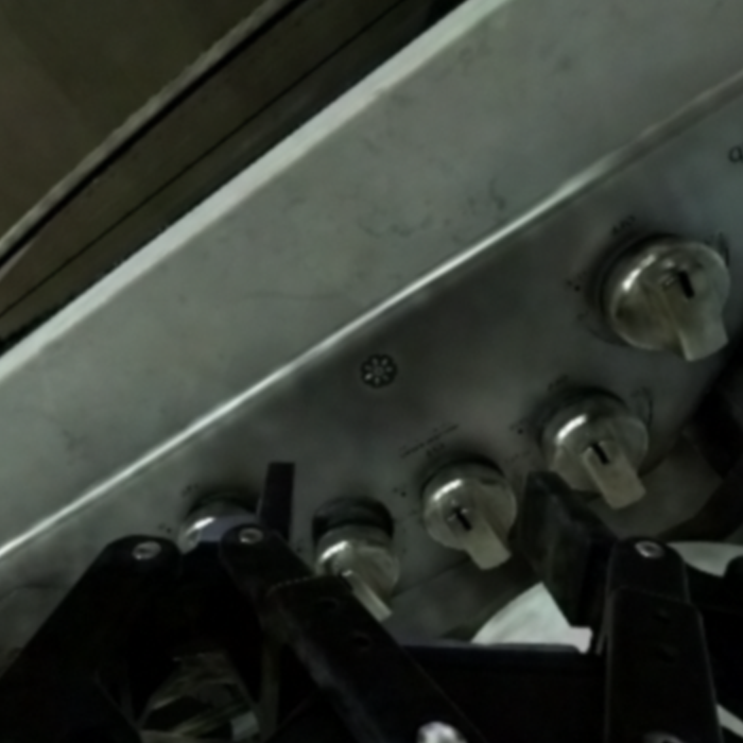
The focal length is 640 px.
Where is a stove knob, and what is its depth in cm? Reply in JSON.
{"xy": [591, 451], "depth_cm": 25.8}
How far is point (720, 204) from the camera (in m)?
0.248
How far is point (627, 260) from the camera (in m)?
0.245
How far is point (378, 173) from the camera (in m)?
0.244
